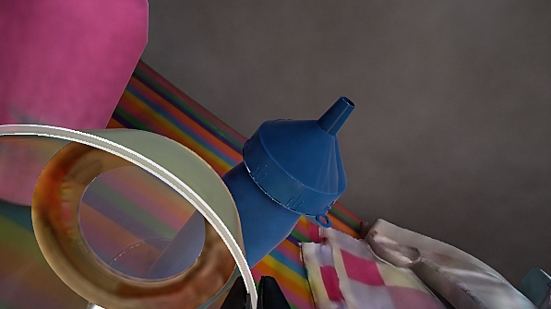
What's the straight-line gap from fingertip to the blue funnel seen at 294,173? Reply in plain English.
It measures 119mm.
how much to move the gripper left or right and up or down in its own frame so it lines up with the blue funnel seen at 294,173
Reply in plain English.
Move 28mm to the right and 10mm down.
